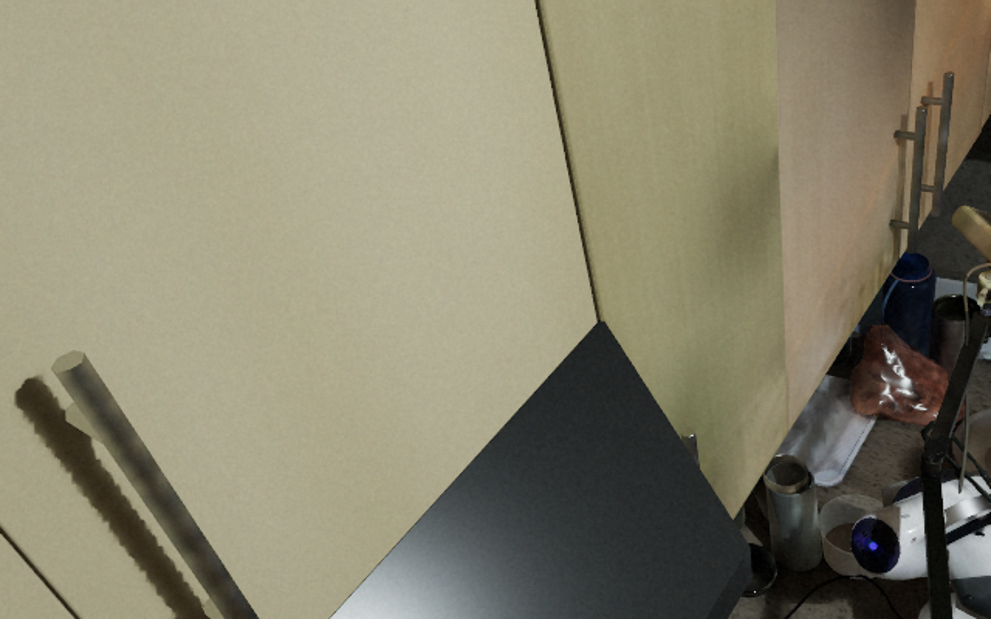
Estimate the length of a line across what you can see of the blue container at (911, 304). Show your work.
True span ≈ 10.1 cm
Opposite edges: (881, 306), (931, 311)
Apparent span = √((931 − 881)² + (311 − 306)²) = 50 px
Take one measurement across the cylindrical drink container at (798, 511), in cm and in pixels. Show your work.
True span ≈ 7.9 cm
Opposite edges: (768, 515), (817, 509)
Apparent span = √((817 − 768)² + (515 − 509)²) = 49 px
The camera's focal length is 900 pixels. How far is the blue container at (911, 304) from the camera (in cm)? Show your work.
Depth = focal length × true span ÷ apparent span = 900 × 10.1 ÷ 50 = 181.8 cm
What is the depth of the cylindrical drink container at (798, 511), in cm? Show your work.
Depth = focal length × true span ÷ apparent span = 900 × 7.9 ÷ 49 = 145.1 cm
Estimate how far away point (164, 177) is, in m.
0.349
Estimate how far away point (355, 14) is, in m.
0.403
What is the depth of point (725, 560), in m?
0.592
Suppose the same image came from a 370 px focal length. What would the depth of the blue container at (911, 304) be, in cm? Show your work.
Depth = focal length × true span ÷ apparent span = 370 × 10.1 ÷ 50 = 74.7 cm
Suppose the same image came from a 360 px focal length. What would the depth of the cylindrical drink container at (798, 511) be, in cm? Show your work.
Depth = focal length × true span ÷ apparent span = 360 × 7.9 ÷ 49 = 58.0 cm
